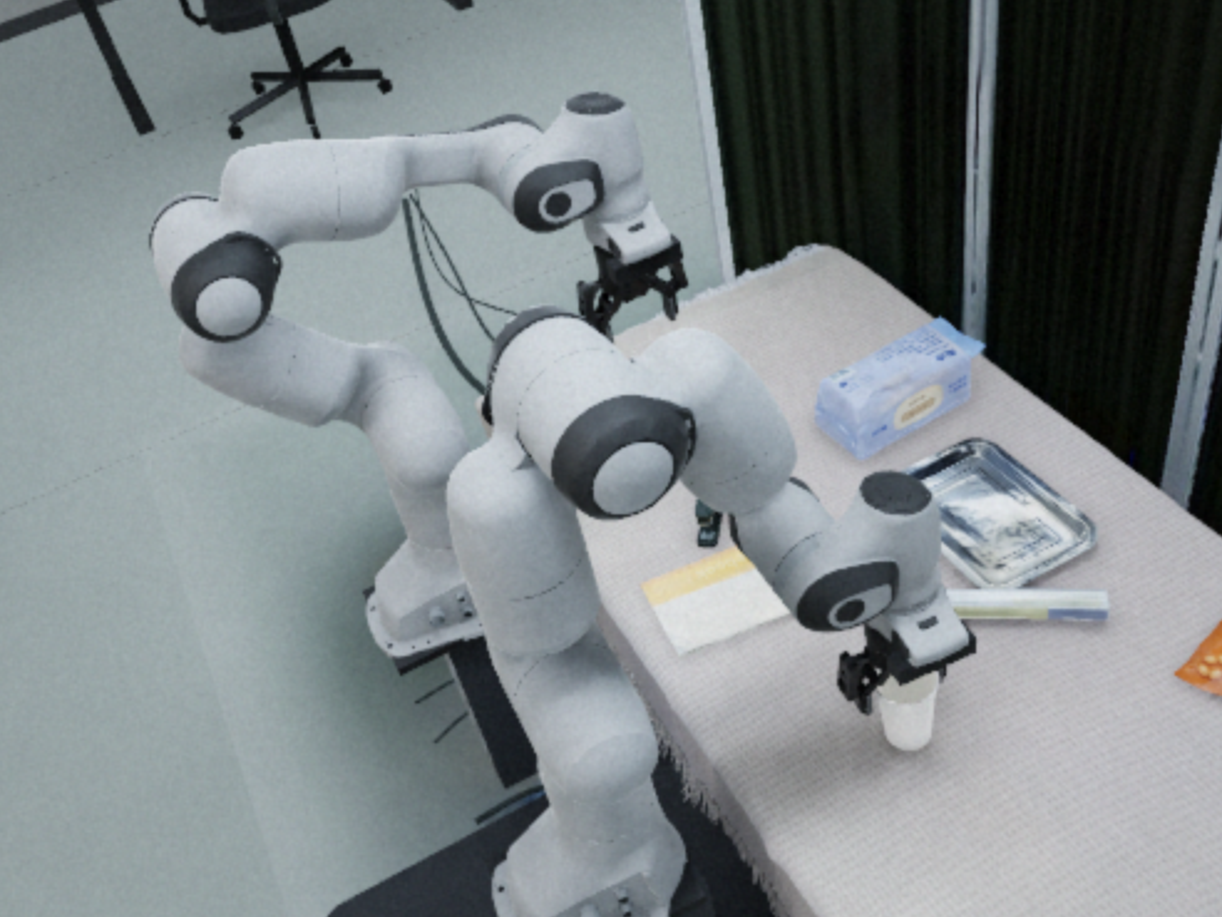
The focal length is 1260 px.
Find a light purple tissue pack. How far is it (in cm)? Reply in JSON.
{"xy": [848, 413], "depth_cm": 181.3}
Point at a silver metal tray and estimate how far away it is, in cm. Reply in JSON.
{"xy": [1017, 535], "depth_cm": 167.6}
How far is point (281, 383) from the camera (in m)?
1.424
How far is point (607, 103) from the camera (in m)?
1.443
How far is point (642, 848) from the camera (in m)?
1.330
